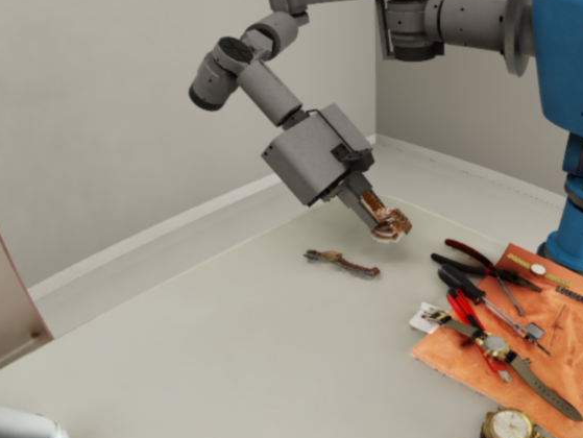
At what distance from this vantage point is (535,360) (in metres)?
0.347

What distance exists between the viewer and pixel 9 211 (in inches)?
60.24

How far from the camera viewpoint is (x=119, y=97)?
5.638ft

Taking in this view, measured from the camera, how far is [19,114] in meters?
1.421

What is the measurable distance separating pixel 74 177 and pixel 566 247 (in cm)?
196.7

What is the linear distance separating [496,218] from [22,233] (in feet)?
8.284

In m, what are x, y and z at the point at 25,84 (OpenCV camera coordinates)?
(-1.211, -0.609, 1.393)

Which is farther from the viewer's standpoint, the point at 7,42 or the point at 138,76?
the point at 138,76

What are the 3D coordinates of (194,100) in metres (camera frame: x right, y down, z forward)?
(-0.143, -0.172, 0.535)

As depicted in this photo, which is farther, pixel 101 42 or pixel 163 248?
pixel 163 248

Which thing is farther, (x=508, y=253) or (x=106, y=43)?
(x=106, y=43)

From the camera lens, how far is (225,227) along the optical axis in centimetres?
214.8

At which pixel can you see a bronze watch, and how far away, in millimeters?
(388, 228), 498 millimeters

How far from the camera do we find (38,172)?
157.4cm

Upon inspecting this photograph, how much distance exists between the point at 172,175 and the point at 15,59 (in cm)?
105.9

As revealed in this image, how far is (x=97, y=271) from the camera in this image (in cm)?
190.6

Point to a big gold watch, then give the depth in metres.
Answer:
[506,429], 0.270 metres

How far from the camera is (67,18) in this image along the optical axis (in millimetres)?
1397

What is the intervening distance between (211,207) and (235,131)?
0.469 meters
